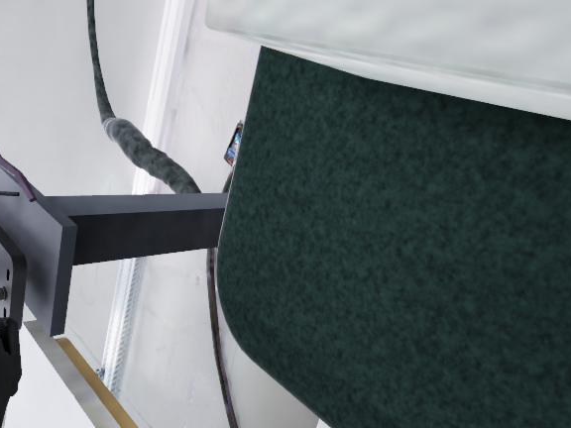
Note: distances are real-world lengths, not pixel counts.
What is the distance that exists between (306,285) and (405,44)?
0.824ft

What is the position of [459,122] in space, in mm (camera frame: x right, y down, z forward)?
(108, -57, 286)

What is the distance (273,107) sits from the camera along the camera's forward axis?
0.392 m

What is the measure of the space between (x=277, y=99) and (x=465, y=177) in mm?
173

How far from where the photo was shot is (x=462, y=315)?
0.954 feet

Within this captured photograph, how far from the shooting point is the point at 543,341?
26.0cm

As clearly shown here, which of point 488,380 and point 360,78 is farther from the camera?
point 360,78

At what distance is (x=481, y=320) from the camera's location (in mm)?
283

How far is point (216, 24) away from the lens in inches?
8.52

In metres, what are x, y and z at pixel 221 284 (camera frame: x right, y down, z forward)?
(-0.062, 0.069, 0.452)

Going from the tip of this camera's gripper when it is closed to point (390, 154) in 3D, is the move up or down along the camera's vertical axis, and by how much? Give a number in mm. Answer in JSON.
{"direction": "up", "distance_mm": 63}

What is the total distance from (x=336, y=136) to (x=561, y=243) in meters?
0.166

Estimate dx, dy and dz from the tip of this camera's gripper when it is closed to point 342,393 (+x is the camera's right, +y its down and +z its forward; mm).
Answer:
(38, 118, 291)

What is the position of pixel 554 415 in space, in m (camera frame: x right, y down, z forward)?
(0.150, 0.113, 0.258)

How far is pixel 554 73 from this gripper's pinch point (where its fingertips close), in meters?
0.106

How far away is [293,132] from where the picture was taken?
377 mm

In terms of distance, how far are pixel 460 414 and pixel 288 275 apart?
0.532 ft

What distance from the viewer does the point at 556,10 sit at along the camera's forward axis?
12.4 cm

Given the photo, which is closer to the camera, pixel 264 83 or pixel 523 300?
pixel 523 300

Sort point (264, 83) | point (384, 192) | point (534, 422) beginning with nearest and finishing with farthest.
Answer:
point (534, 422)
point (384, 192)
point (264, 83)

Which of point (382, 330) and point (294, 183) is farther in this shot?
point (294, 183)

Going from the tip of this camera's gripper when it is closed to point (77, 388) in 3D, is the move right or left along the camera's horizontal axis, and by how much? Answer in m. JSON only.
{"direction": "left", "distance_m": 0.196}

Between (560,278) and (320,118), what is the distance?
0.196m

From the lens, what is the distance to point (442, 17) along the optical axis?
145mm

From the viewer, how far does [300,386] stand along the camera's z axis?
1.277 ft

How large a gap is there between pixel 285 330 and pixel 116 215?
225mm

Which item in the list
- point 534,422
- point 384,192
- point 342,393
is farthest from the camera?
point 342,393
